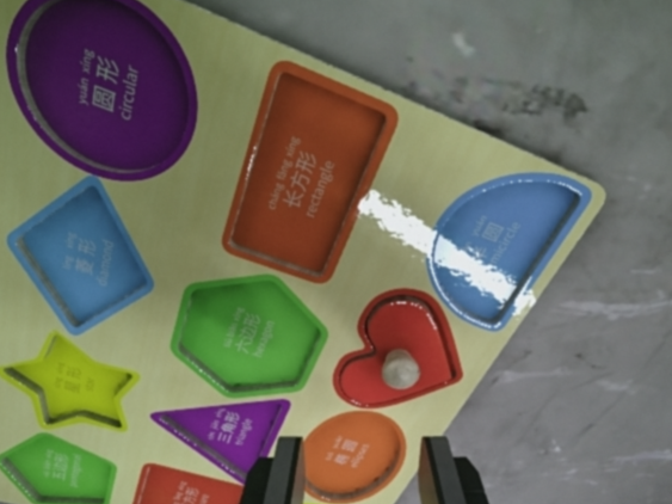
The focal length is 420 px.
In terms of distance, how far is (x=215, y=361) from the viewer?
16.1cm

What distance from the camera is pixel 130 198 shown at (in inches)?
5.15

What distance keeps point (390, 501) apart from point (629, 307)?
130 mm

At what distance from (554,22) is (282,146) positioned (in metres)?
0.081

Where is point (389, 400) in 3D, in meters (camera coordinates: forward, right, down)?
(0.164, 0.021, 0.059)

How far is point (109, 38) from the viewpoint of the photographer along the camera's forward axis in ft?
0.380

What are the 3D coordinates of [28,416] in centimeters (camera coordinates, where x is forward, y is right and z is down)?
(17.1, -12.2, 6.5)

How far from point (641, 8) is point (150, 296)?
0.549ft

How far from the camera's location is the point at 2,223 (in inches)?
5.34

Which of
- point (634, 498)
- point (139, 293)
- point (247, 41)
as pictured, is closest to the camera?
point (247, 41)

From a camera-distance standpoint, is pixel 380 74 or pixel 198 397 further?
pixel 198 397

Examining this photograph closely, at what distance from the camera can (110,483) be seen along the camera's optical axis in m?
0.187

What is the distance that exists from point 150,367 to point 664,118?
188mm

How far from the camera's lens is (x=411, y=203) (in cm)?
12.9

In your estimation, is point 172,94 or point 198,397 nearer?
point 172,94

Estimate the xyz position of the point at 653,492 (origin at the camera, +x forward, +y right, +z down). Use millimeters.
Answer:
(192, 151, 114)

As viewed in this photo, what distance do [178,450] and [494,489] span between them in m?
0.144

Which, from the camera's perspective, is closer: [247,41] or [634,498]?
[247,41]

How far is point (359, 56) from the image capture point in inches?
4.64

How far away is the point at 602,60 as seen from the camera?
0.116 metres

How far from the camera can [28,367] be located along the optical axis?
0.165 meters

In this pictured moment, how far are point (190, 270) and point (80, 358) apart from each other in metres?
0.063

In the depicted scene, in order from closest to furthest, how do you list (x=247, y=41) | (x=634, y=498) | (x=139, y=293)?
(x=247, y=41), (x=139, y=293), (x=634, y=498)
